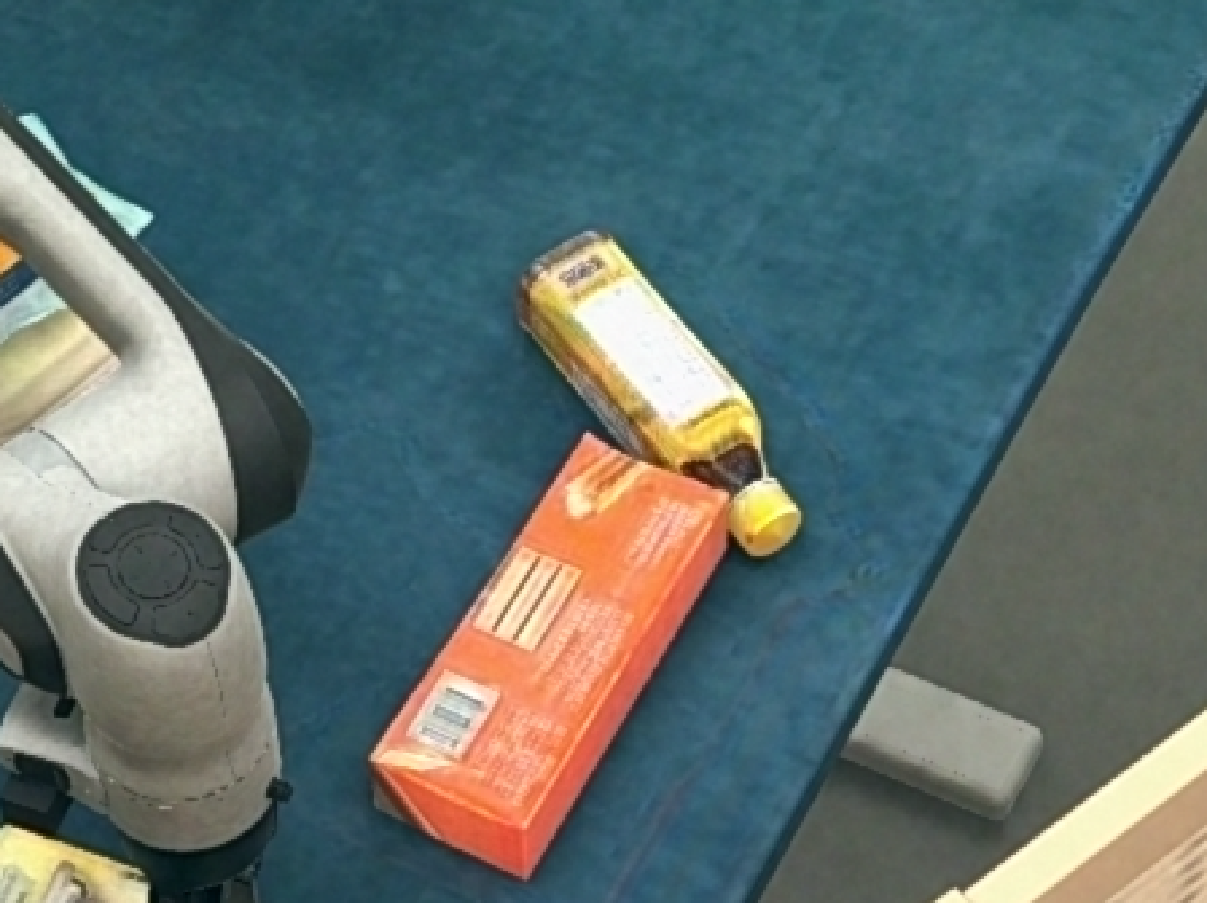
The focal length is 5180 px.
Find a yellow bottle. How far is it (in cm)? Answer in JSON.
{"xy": [587, 275], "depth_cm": 275.7}
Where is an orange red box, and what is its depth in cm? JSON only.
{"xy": [638, 554], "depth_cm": 267.6}
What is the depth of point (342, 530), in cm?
274.7
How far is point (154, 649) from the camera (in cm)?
228.3
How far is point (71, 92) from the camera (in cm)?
290.0
